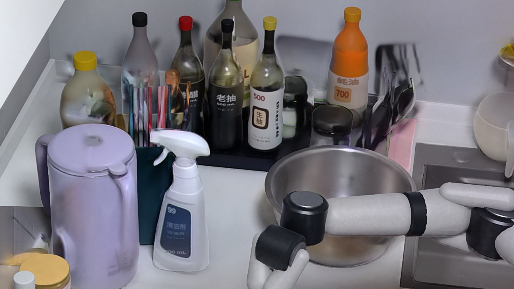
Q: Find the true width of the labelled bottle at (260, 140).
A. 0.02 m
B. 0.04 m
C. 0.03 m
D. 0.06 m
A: D
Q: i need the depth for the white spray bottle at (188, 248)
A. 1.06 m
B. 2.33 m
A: B
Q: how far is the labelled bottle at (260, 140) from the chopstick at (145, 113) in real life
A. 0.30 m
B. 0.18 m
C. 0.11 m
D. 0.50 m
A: A
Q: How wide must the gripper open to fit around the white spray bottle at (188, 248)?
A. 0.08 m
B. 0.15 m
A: A
